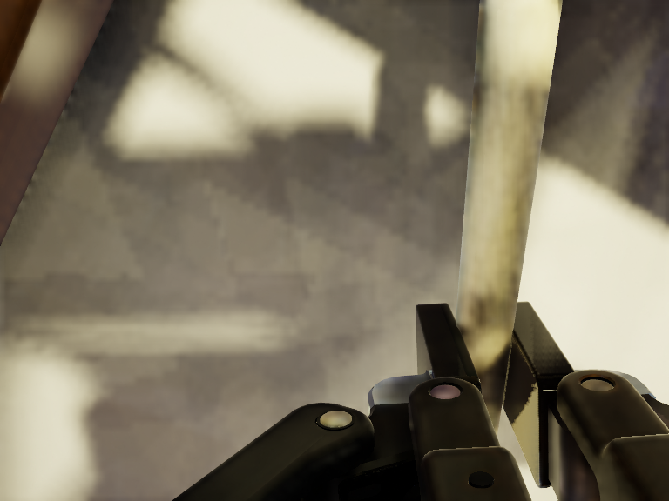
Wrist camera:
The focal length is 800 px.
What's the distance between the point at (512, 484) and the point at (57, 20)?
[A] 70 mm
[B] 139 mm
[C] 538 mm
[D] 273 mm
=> [A]
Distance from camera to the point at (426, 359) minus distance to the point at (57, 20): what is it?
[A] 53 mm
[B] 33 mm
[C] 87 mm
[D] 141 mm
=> [C]
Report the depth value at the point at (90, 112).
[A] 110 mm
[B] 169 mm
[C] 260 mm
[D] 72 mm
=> [B]
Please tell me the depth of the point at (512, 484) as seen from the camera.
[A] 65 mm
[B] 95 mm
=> [B]
